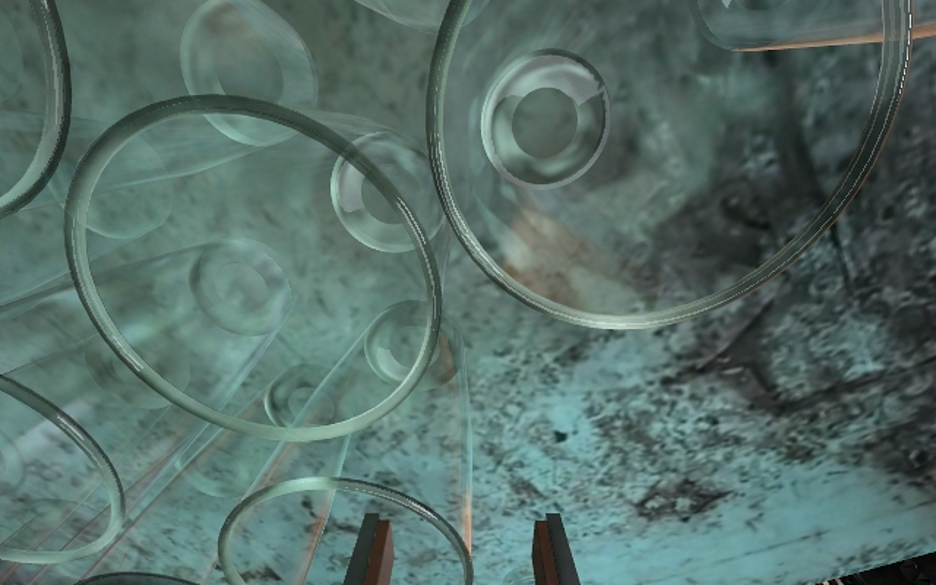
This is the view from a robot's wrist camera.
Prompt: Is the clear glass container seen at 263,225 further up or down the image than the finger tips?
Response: up

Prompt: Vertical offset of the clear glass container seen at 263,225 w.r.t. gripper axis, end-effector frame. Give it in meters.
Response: 0.074 up

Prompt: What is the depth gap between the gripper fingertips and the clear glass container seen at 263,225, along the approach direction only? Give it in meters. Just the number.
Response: 0.044

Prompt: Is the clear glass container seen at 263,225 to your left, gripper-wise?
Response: yes

